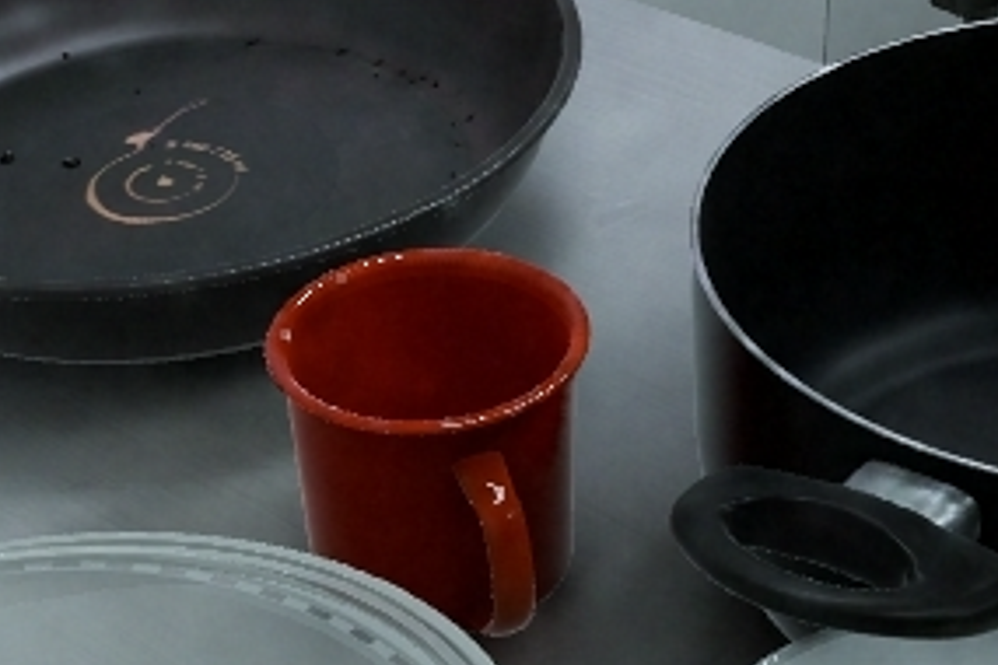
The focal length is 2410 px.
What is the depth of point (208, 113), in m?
0.94
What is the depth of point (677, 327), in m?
0.81
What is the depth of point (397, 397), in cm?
73.8
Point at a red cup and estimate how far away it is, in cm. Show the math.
Location: (425, 404)
Edges: (291, 427), (573, 450)
Apparent span = √((573 − 291)² + (450 − 427)²) = 283 px
Physical span ≈ 8.1 cm
Depth = focal length × physical span / apparent span = 2410 × 8.1 / 283 = 69.0 cm
